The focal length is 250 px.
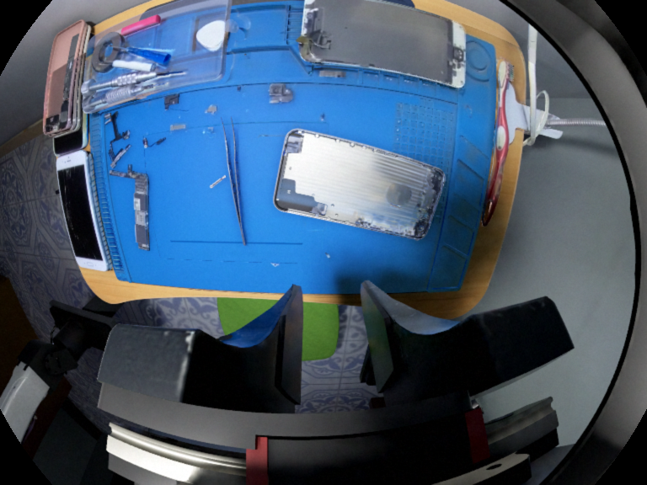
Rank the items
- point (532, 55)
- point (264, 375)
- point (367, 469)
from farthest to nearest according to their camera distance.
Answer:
point (532, 55)
point (264, 375)
point (367, 469)

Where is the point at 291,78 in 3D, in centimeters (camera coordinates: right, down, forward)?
(-2.8, -14.4, 18.6)

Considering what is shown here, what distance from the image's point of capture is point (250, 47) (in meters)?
0.165

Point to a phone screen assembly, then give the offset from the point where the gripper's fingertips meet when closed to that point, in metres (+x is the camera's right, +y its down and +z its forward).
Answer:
[344,31], offset (0.015, -0.200, 0.016)

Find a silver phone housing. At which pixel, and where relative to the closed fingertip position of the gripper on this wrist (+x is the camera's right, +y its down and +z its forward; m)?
(384, 178), offset (0.054, -0.083, 0.083)

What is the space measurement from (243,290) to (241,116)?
183 millimetres

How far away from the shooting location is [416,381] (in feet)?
0.197

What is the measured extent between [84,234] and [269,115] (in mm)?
274

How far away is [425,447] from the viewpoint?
22mm

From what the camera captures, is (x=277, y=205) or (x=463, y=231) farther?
(x=463, y=231)

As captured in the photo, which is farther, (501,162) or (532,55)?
(501,162)

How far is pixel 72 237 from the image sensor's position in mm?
216

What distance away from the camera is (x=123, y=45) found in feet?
0.453

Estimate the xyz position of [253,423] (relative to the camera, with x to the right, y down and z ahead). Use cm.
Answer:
(-0.9, 2.2, 2.4)

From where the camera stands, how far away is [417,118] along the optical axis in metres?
0.204

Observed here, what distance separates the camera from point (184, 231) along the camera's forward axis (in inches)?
9.34

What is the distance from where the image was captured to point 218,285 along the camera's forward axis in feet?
0.869

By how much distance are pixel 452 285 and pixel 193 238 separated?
1.007ft

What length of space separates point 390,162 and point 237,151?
0.462 feet

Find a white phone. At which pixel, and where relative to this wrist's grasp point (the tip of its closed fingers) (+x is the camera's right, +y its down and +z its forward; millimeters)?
(79, 198), offset (-296, -76, 54)

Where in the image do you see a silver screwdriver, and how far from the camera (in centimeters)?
(121,91), 15.2 centimeters
